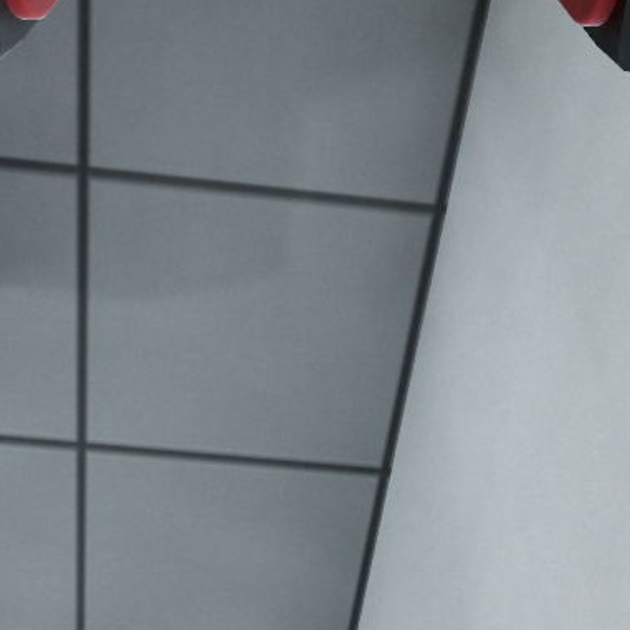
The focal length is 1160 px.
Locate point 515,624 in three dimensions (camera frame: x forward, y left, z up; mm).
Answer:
(666, -116, -179)

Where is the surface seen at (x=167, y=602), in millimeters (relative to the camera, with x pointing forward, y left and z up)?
(1317, 167, -327)

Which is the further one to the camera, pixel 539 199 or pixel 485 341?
pixel 485 341

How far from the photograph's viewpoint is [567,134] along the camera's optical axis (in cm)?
66.2

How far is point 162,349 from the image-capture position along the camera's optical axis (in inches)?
44.05

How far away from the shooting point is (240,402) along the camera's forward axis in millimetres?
1155

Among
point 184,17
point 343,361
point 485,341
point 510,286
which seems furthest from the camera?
point 343,361

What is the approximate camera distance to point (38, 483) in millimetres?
1215

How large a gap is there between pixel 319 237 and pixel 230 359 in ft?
0.529

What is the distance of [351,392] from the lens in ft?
3.769

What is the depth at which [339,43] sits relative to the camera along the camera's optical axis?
0.949 metres

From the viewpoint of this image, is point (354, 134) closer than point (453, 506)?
No

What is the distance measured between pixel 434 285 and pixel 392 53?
22.0 centimetres

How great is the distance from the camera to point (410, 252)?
1.059 meters

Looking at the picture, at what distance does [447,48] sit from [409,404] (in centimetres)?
35.6

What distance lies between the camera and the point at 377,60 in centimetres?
95.7

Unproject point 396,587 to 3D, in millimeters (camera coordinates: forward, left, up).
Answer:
(1103, -77, -261)

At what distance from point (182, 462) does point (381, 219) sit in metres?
0.346

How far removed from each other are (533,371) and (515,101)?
0.716 feet

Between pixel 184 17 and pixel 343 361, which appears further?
pixel 343 361

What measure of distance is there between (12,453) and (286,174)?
1.400 feet

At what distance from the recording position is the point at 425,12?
93.4 centimetres

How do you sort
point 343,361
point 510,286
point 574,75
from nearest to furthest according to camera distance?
1. point 574,75
2. point 510,286
3. point 343,361
